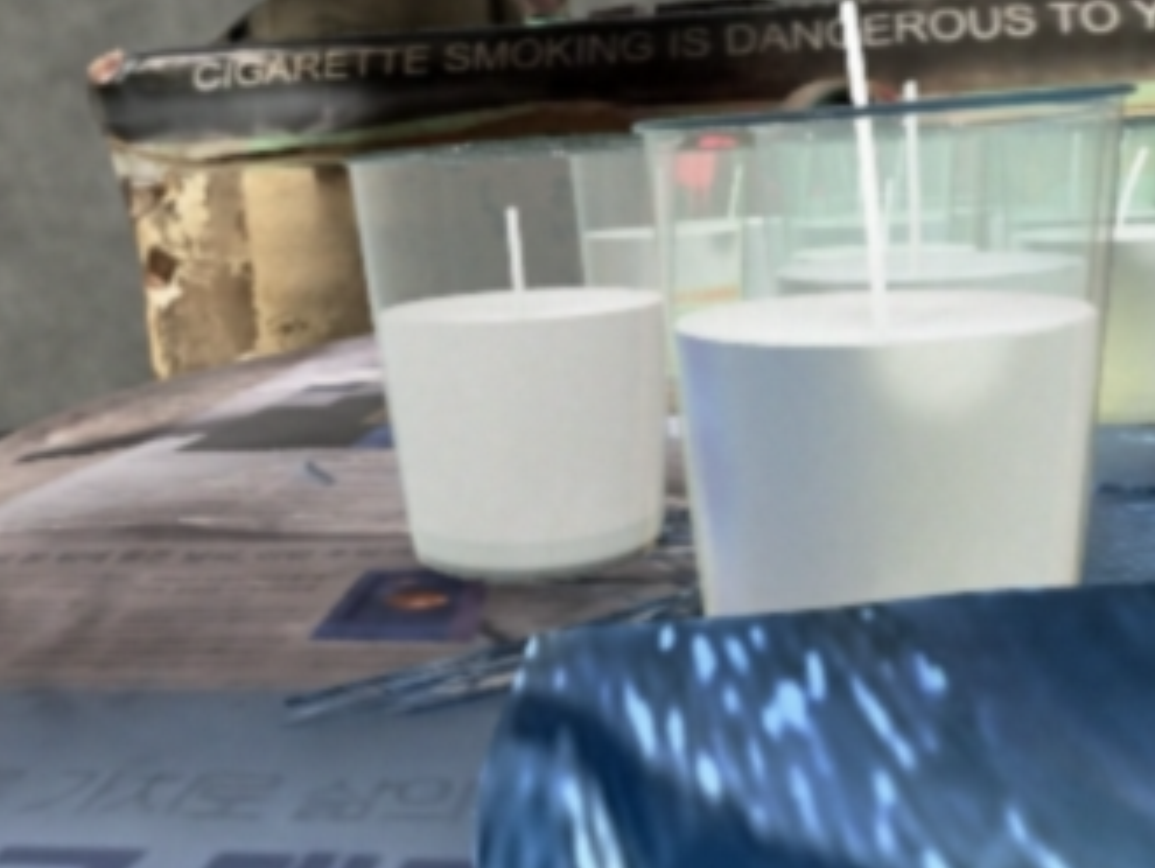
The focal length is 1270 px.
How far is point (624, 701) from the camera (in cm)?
14.1
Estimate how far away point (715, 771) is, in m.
0.130
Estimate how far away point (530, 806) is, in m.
0.136
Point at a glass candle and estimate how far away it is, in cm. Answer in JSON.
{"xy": [551, 302], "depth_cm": 23.5}
